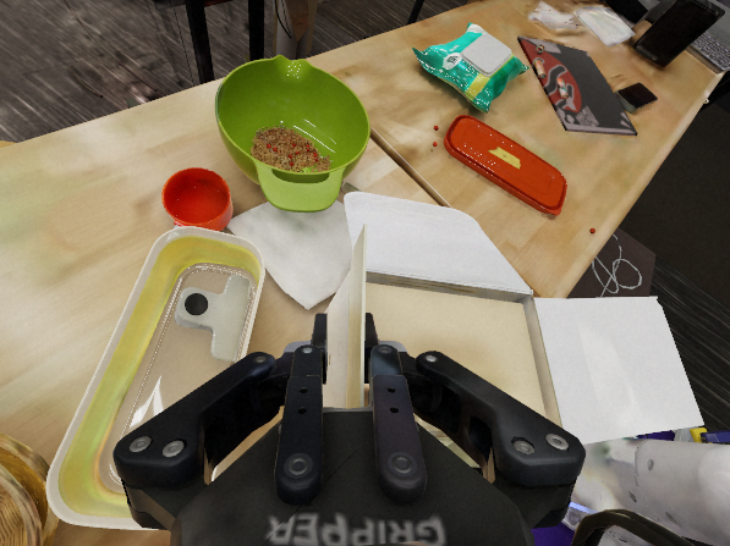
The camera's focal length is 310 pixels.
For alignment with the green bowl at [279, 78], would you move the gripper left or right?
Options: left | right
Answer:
left
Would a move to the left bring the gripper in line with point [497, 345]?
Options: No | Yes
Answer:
No
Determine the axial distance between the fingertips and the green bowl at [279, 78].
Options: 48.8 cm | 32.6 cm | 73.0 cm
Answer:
32.6 cm
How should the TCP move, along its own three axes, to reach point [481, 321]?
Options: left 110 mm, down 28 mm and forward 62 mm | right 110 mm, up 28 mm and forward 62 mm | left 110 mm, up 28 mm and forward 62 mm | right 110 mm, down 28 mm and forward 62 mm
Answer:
right 110 mm, down 28 mm and forward 62 mm
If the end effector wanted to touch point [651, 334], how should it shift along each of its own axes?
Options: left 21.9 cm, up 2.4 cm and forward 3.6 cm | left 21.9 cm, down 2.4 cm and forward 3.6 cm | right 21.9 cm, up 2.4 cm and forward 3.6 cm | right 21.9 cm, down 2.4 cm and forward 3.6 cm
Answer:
right 21.9 cm, down 2.4 cm and forward 3.6 cm
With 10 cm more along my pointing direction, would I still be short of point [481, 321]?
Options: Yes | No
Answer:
No
